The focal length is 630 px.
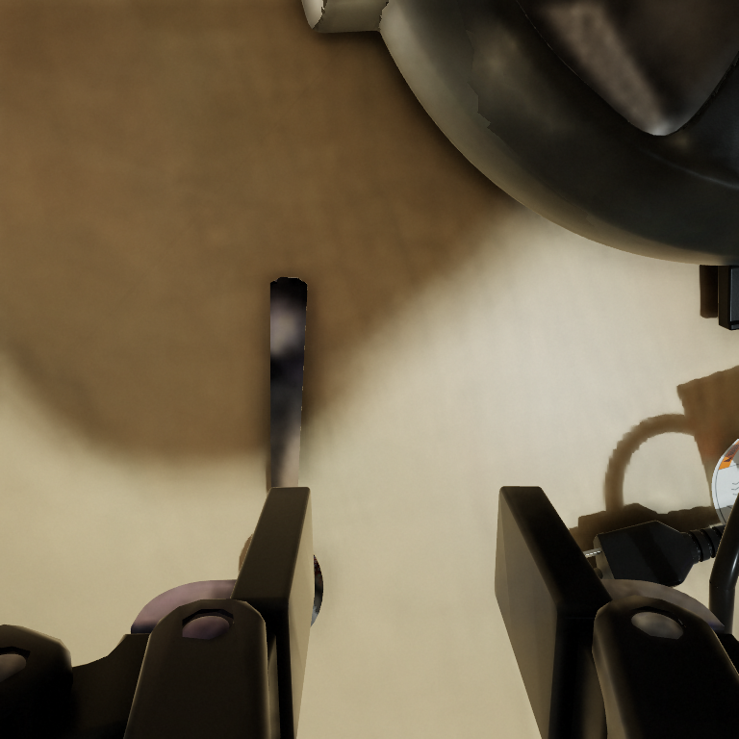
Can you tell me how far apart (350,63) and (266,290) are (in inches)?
3.19

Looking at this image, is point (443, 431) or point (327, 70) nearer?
point (327, 70)

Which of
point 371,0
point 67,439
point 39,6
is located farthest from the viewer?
point 67,439

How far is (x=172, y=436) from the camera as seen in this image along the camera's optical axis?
237 millimetres

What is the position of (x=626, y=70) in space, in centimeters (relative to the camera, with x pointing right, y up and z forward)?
(6.9, 8.0, 16.7)

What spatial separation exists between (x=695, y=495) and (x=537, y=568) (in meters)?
0.193

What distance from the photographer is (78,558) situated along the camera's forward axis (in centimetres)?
24.9

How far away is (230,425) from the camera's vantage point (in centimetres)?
23.6

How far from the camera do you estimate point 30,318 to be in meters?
0.227

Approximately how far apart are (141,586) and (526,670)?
204 mm

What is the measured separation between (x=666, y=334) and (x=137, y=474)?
0.205 m

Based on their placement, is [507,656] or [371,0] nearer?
[371,0]

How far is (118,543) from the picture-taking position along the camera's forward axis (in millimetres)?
247

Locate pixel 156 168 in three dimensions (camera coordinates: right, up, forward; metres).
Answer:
(-0.073, 0.069, 0.215)

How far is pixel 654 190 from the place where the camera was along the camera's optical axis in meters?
0.178

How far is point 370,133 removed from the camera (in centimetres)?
21.3

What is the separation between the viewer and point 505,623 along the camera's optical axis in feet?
0.337

